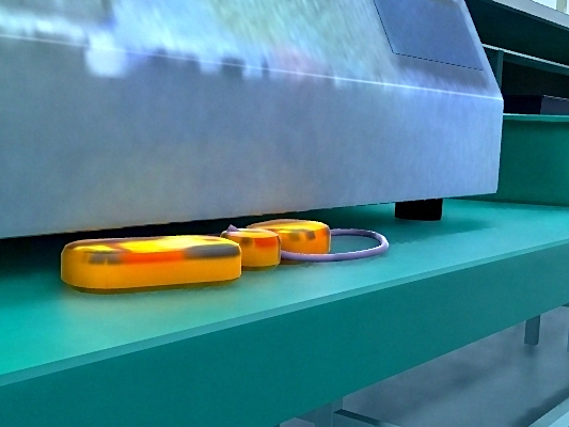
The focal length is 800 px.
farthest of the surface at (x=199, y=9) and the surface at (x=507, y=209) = The surface at (x=507, y=209)
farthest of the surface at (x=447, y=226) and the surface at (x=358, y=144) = The surface at (x=447, y=226)
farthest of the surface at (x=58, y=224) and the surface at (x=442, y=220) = The surface at (x=442, y=220)
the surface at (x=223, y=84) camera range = 26.3 centimeters
